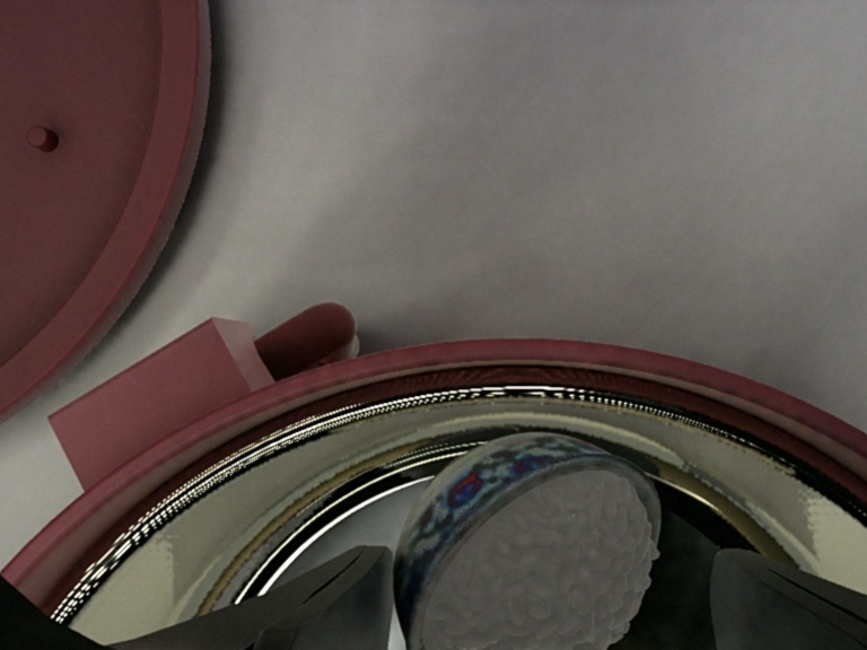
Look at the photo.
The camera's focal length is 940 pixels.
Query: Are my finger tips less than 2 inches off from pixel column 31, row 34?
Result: No
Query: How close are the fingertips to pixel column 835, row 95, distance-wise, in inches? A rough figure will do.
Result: 4 inches
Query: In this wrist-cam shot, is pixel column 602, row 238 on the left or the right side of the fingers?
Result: Right
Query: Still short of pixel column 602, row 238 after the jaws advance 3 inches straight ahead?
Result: No
